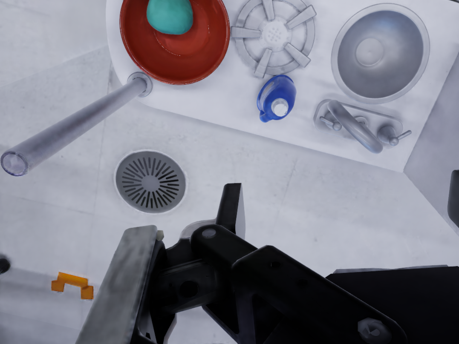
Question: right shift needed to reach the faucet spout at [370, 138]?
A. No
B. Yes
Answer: B

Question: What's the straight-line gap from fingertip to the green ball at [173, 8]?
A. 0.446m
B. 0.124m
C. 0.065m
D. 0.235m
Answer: A

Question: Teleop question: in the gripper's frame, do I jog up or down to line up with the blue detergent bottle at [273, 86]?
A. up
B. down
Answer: B

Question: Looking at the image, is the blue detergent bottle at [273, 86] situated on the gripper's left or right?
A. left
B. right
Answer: A

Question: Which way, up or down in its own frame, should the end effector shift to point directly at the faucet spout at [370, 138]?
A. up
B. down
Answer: B

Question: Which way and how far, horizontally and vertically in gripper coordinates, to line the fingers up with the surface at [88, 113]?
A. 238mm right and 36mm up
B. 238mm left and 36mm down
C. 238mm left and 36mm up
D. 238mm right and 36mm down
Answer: B

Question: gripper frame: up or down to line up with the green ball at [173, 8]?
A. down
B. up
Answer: B

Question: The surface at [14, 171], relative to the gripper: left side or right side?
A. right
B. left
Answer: B

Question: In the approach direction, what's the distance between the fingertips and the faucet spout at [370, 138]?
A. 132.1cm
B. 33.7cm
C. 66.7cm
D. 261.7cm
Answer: B

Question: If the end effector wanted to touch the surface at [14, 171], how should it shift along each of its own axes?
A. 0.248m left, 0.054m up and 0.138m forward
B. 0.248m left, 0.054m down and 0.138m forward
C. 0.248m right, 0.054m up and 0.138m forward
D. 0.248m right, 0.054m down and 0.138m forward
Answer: B

